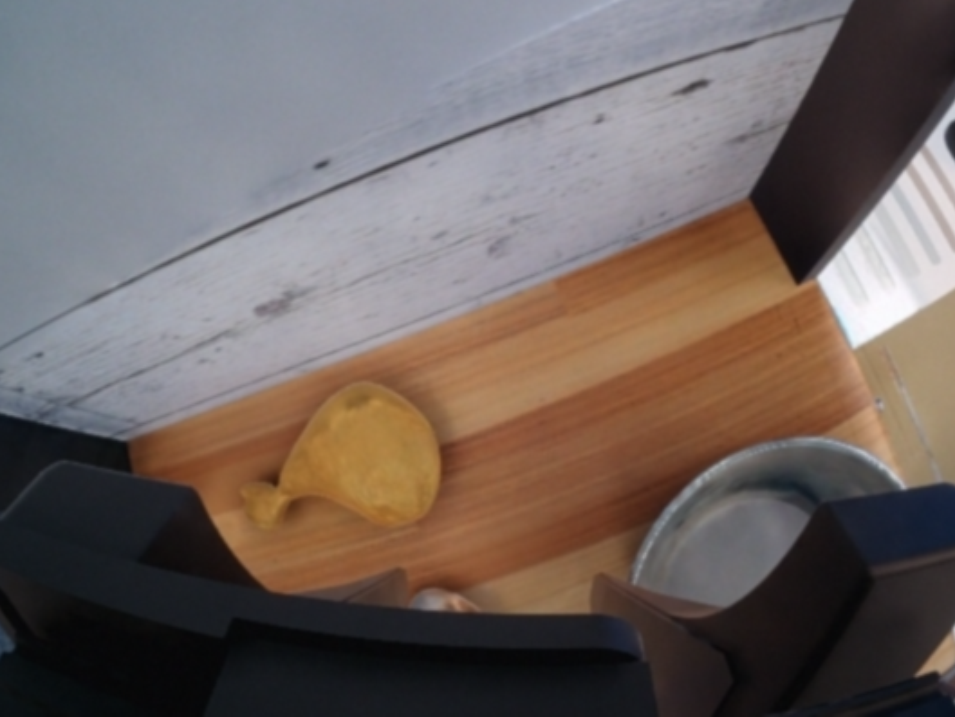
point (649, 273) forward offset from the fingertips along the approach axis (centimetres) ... 12.4
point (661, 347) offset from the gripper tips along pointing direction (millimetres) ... 102
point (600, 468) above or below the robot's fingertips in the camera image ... above
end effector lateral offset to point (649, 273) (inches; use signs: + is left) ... -2.4
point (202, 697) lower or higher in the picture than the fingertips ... lower
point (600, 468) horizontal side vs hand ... right
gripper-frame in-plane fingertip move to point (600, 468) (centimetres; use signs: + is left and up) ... (-3.8, -1.7)
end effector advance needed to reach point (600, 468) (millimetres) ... 72
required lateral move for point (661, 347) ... right
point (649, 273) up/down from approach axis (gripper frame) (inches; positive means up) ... 1.8
